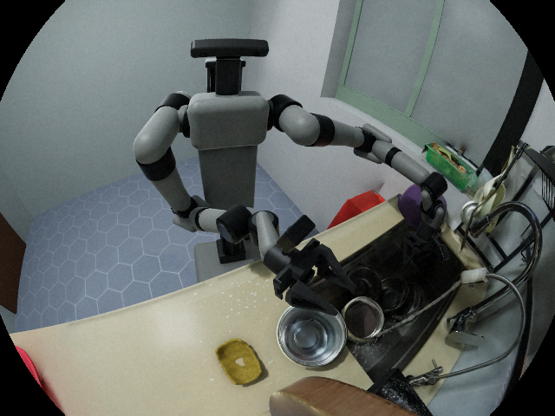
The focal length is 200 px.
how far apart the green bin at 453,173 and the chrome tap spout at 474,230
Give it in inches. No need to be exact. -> approx 13in
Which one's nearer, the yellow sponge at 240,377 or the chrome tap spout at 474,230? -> The yellow sponge is closest.
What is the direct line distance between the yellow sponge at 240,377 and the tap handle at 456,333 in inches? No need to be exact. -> Best guess: 21in.
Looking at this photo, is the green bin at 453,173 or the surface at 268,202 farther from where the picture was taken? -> The farther one is the surface at 268,202.
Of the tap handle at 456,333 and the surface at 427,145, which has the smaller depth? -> The nearer one is the tap handle at 456,333.
